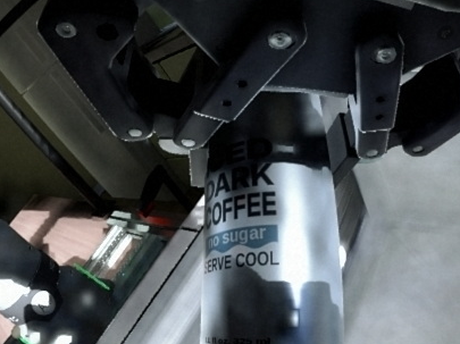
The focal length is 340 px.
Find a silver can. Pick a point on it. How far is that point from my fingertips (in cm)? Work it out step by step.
Where the fingertips would meet: at (262, 173), depth ≈ 16.7 cm
Silver can: at (281, 226), depth ≈ 11.3 cm
Forward = object depth - fingertip depth = 11.3 - 16.7 = -5.4 cm
Right of the fingertips ≈ -0.4 cm
Down from the fingertips ≈ 2.4 cm
Distance = √(forward² + right² + down²) = √((-5.4)² + (-0.4)² + 2.4²) = 5.9 cm
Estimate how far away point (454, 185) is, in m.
0.33
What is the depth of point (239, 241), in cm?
11.7
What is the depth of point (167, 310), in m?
0.24
